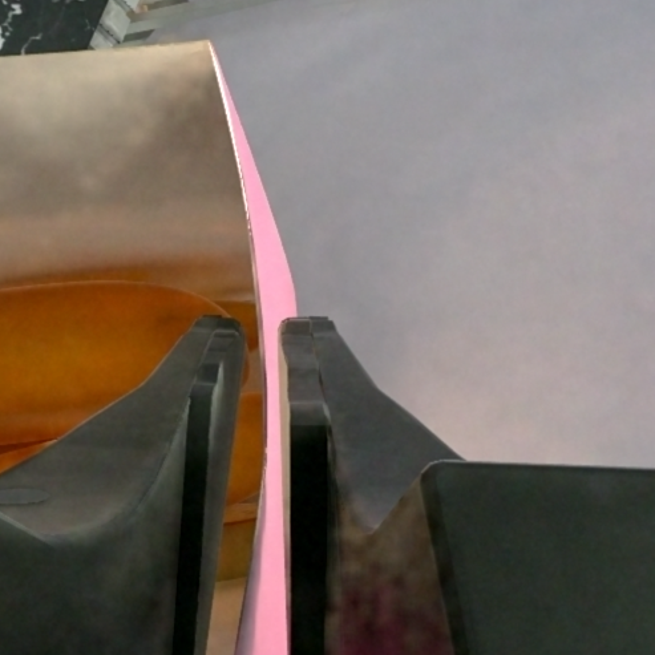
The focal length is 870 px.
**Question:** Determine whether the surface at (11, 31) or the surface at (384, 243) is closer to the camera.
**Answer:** surface at (384, 243)

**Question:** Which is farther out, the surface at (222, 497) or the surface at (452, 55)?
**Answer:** surface at (452, 55)

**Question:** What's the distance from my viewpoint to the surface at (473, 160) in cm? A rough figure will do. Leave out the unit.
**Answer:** 44

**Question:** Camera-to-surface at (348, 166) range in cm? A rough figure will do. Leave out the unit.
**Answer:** 49

